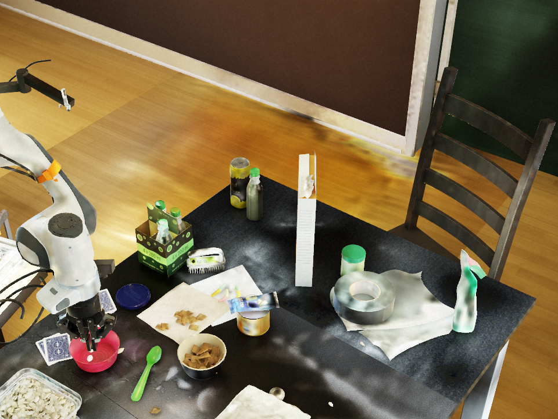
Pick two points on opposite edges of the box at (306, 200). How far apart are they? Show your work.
True size ≈ 34.8 cm
Edge pixels: (303, 286), (308, 153)
Apparent size = √((308 - 303)² + (286 - 153)²) = 133 px
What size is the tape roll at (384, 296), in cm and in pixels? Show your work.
True size ≈ 15.1 cm
Edge pixels: (333, 294), (394, 301)
Apparent size = √((394 - 333)² + (301 - 294)²) = 61 px
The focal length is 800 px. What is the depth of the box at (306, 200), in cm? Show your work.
Distance = focal length × true size / apparent size = 800 × 34.8 / 133 = 209.3 cm
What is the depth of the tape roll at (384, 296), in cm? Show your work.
Distance = focal length × true size / apparent size = 800 × 15.1 / 61 = 198.0 cm
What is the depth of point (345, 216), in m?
2.36
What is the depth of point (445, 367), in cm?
190.0
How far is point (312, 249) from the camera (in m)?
2.05
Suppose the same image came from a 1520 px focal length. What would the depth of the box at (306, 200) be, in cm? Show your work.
Distance = focal length × true size / apparent size = 1520 × 34.8 / 133 = 397.7 cm
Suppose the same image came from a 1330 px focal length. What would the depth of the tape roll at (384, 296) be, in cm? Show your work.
Distance = focal length × true size / apparent size = 1330 × 15.1 / 61 = 329.2 cm
